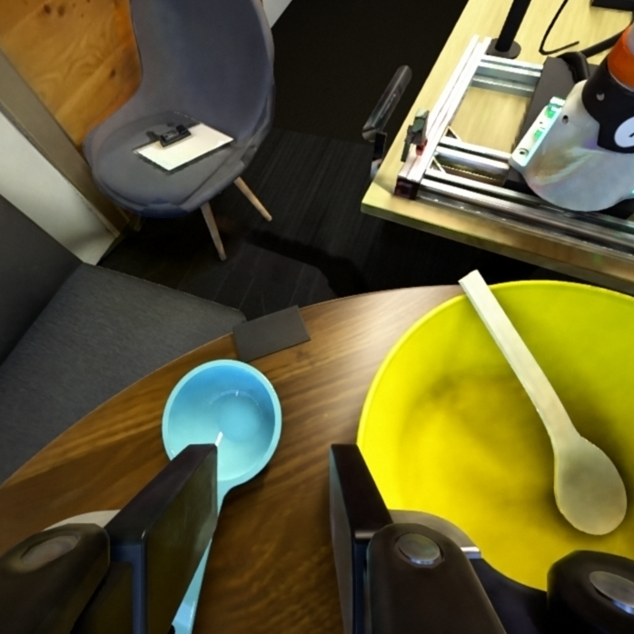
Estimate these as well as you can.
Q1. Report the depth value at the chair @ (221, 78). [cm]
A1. Close to 122.6 centimetres.

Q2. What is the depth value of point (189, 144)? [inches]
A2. It's about 46.1 inches away.

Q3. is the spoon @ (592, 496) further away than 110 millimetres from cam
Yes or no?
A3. yes

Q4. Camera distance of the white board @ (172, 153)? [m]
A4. That's 1.150 metres.

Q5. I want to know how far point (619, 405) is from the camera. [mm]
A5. Depth: 170 millimetres.

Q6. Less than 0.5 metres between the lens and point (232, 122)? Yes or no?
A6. no

